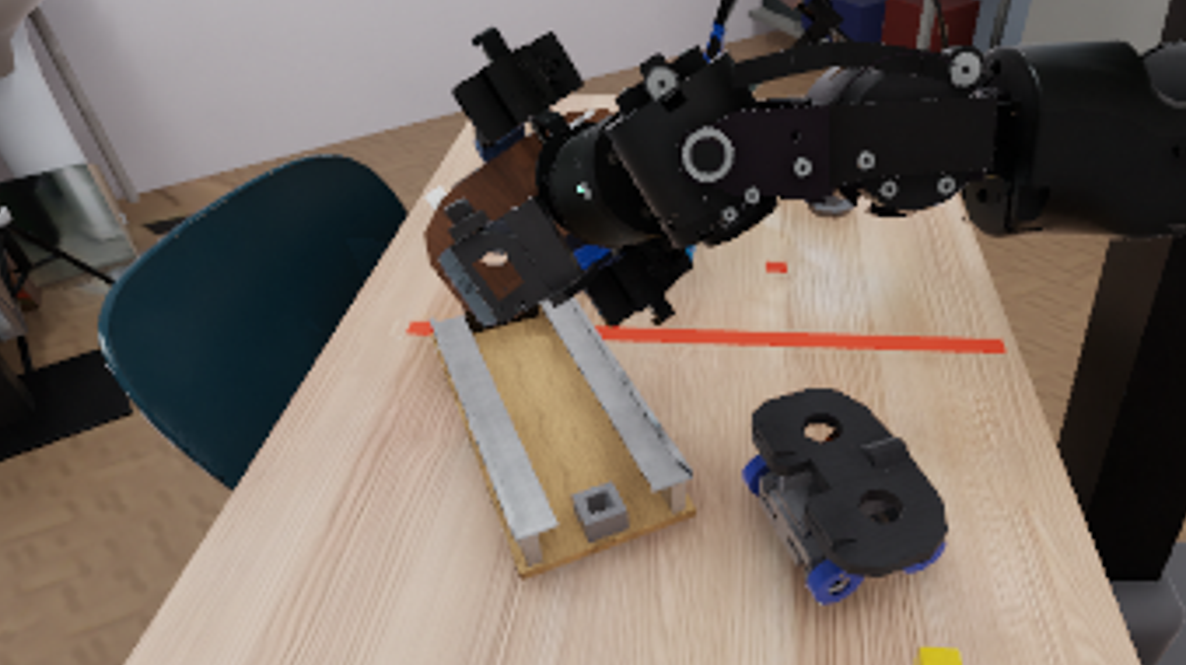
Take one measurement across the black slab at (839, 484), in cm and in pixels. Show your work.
Physical size: about 9.5 cm
Edges: (773, 524), (906, 444)
Size in the image = sqrt((906 - 773)^2 + (524 - 444)^2) = 155 px
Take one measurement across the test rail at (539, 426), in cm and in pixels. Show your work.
Physical size: about 12.5 cm
Edges: (472, 452), (636, 391)
Size in the image = sqrt((636 - 472)^2 + (452 - 391)^2) = 175 px
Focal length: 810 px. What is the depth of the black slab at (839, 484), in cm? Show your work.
Depth = focal length * physical size / size in the image = 810 * 9.5 / 155 = 49.6 cm
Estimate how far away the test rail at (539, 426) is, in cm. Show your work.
Depth = focal length * physical size / size in the image = 810 * 12.5 / 175 = 57.9 cm
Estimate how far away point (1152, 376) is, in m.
0.627
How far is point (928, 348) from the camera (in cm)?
67.3
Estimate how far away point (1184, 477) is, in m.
0.699
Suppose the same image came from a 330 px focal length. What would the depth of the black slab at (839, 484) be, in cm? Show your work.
Depth = focal length * physical size / size in the image = 330 * 9.5 / 155 = 20.2 cm
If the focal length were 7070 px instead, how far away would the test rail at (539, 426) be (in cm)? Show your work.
Depth = focal length * physical size / size in the image = 7070 * 12.5 / 175 = 505.0 cm
